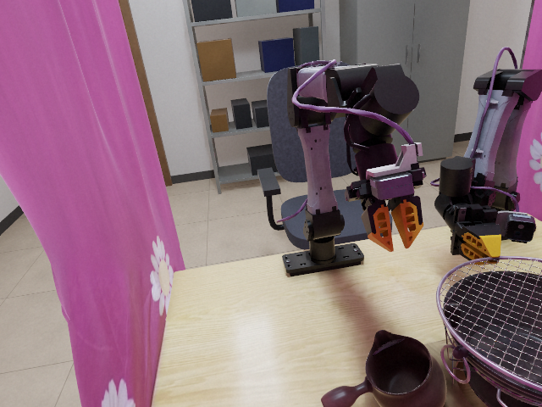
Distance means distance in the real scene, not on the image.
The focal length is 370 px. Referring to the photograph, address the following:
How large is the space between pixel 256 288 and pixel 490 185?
0.565 meters

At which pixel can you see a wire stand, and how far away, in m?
(498, 396), 0.443 m

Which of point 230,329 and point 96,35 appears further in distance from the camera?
point 230,329

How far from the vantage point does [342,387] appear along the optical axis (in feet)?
1.836

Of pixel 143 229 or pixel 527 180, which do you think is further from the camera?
pixel 527 180

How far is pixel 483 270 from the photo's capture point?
850mm

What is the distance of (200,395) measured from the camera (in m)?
0.635

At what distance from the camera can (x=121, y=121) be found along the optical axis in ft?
2.263

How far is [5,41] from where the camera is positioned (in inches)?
13.72

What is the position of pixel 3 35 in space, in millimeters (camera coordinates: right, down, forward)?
(-253, -159, 348)

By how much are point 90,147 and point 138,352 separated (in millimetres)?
332

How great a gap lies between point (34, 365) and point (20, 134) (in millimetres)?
1811

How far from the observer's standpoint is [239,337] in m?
0.744

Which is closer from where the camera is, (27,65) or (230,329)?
(27,65)

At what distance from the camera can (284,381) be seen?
642 millimetres

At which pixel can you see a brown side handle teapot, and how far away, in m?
(388, 369), 0.614 m

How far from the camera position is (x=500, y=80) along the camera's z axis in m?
0.786

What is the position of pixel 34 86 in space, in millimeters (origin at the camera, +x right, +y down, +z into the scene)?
(-252, -125, 391)

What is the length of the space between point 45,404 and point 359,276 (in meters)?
1.457

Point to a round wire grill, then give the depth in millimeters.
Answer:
[446, 275], 578 millimeters
